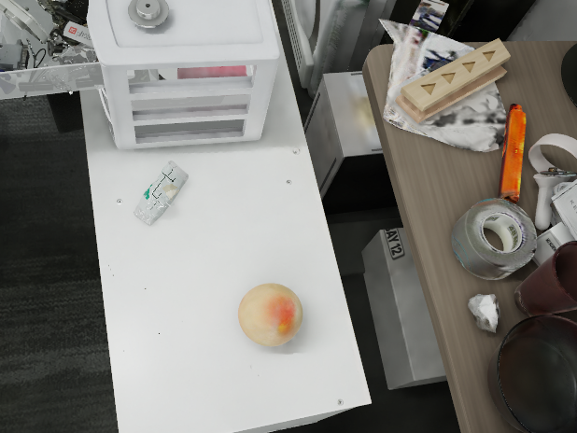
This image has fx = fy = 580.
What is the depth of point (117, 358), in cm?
67.0
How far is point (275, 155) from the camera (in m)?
0.799
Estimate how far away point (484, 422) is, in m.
0.797
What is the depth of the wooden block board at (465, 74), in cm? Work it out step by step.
Real size ≈ 20.7 cm
Edges: (402, 109), (507, 51)
Size in pixels = √((507 - 402)² + (109 - 51)²) = 120 px
Depth = focal length · real size / size in pixels = 580 · 20.7 / 120 = 100.0 cm
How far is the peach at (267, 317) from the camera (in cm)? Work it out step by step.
Real size ≈ 7.3 cm
Edges: (248, 336), (293, 292)
Size in pixels = √((293 - 248)² + (336 - 292)²) = 63 px
Depth = focal length · real size / size in pixels = 580 · 7.3 / 63 = 67.2 cm
